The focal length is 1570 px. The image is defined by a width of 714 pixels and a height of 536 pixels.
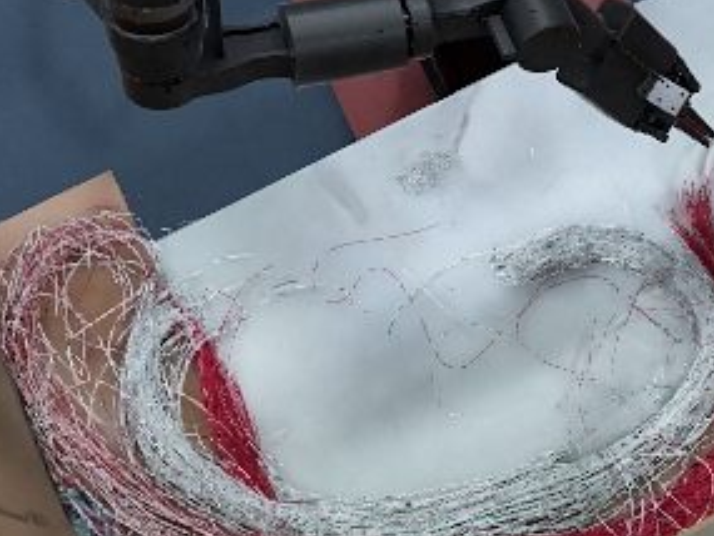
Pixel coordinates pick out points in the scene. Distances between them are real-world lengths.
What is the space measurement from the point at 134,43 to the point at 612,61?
474 millimetres

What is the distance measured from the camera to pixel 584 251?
1702 millimetres

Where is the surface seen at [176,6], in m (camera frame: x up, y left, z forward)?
(0.198, 0.136, 1.194)

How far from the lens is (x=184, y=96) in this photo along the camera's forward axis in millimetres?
1279

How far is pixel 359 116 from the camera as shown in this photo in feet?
7.911

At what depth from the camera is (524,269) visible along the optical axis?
1.712 metres

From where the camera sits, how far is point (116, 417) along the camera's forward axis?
1.777m

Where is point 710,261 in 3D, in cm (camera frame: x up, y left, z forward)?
(0.6, -38.0, 167.3)

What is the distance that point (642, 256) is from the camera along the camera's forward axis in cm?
168.6

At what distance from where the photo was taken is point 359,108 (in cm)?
241.5

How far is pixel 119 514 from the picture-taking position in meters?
1.745

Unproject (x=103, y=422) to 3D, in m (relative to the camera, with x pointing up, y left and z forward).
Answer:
(-0.167, 0.276, 1.778)

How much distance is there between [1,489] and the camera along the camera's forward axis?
5.051 ft
